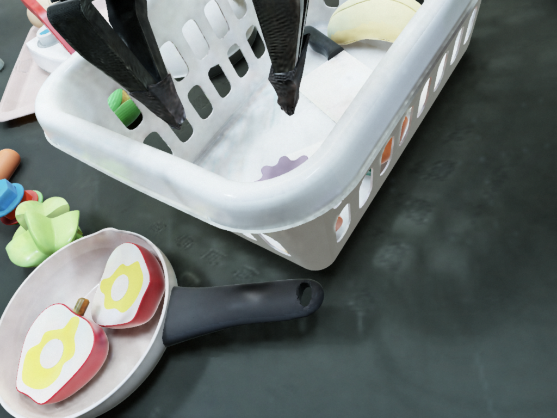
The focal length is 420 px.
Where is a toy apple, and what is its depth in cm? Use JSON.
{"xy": [137, 275], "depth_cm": 25.1}
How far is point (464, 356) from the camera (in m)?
0.206
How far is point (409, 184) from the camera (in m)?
0.272
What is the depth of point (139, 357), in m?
0.252
